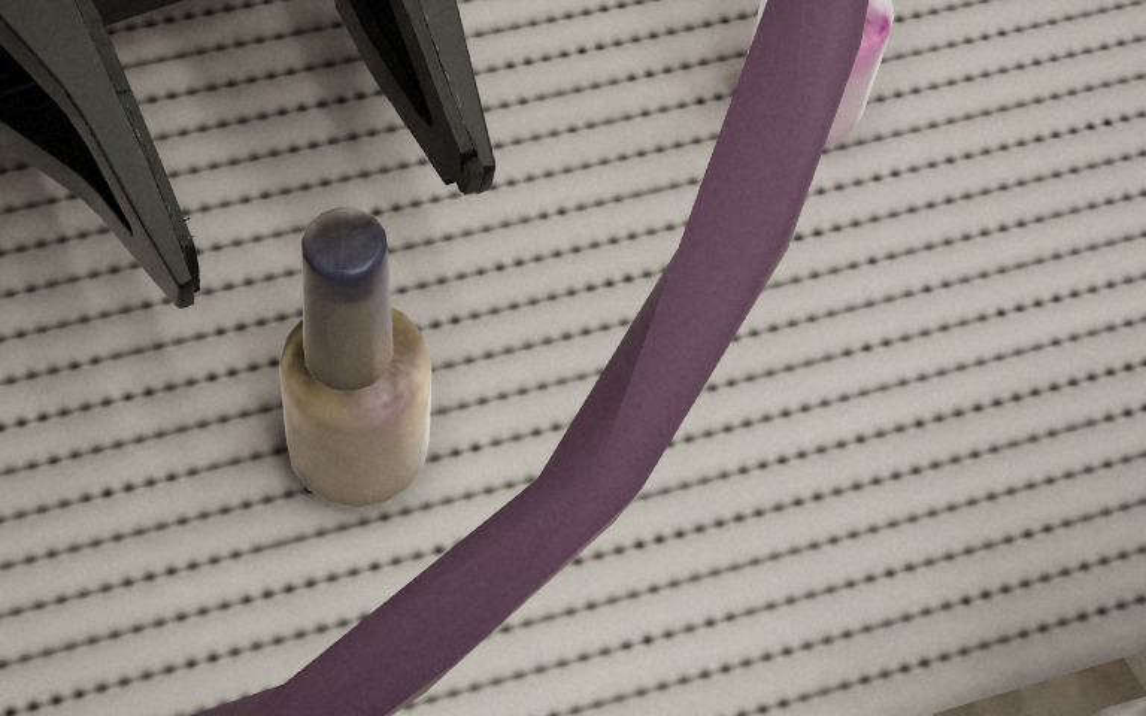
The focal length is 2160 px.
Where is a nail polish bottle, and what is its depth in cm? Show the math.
Location: (390, 428)
Edge pixels: (283, 416), (430, 400)
Span in pixels = √((430 − 283)² + (416 − 400)²) = 148 px
Actual span ≈ 2.7 cm
Distance = focal length × actual span ÷ span in pixels = 2160 × 2.7 ÷ 148 = 39.4 cm
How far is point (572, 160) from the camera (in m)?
0.45
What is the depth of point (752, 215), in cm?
14.3
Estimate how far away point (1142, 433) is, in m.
0.43
